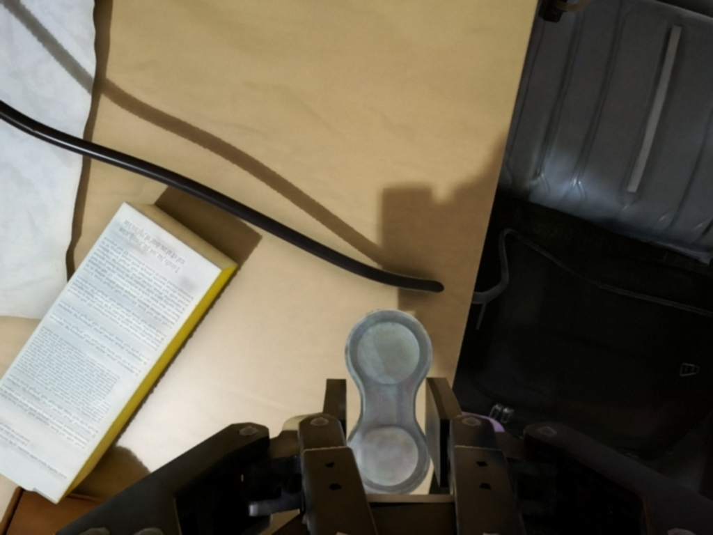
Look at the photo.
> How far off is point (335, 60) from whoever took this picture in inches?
10.0
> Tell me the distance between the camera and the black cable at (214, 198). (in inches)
8.7
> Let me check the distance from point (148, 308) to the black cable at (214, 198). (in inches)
2.2
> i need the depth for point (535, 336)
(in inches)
31.6
